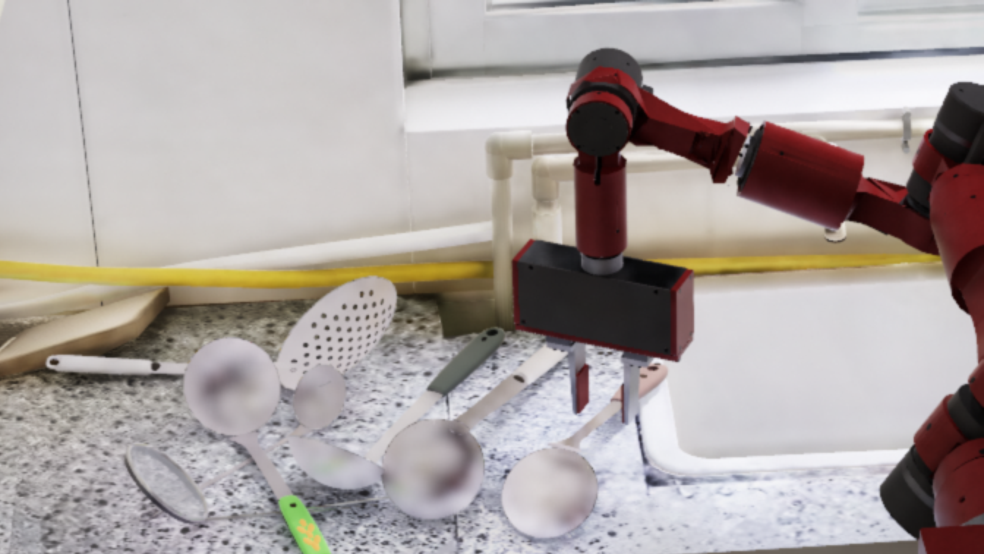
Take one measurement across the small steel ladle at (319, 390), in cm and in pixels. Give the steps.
Actual size ≈ 6.1 cm
Edge pixels: (317, 429), (322, 365)
Size in pixels = sqrt((322 - 317)^2 + (429 - 365)^2) = 64 px
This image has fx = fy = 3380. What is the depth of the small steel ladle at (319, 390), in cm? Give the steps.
Distance from the camera = focal length * actual size / size in pixels = 3380 * 6.1 / 64 = 322.2 cm
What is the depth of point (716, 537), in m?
3.004
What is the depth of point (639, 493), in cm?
306.9
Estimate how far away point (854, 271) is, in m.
3.382
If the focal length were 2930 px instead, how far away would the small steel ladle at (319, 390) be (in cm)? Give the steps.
Distance from the camera = focal length * actual size / size in pixels = 2930 * 6.1 / 64 = 279.3 cm
